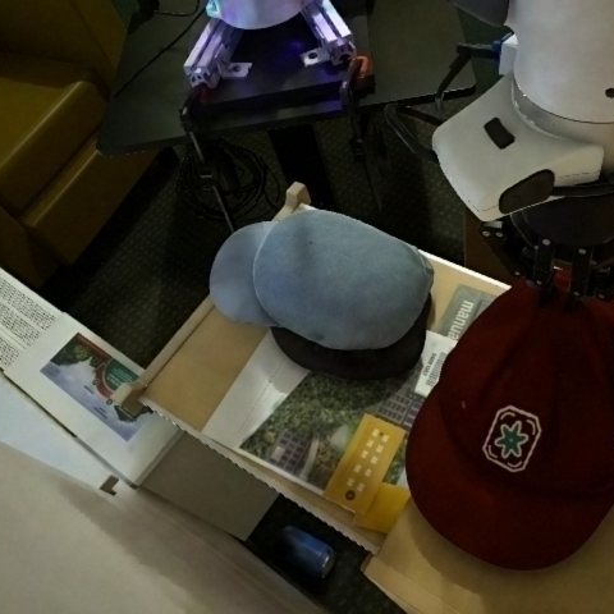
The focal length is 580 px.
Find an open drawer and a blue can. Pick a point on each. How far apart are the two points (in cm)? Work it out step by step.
Open drawer: pixel (186, 392), depth ≈ 70.0 cm
Blue can: pixel (306, 546), depth ≈ 119.5 cm
Offset in the image plane ≈ 40.2 cm
Depth offset = 119.5 - 70.0 = 49.5 cm
Distance = sqrt(offset in the image plane^2 + depth offset^2) = sqrt(40.2^2 + 49.5^2) = 63.8 cm
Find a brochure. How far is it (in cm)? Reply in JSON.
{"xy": [288, 440], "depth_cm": 64.7}
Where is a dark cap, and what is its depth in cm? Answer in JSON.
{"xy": [343, 361], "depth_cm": 65.3}
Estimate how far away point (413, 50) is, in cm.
92.8
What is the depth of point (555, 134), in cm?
29.2
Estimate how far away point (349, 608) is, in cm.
118.1
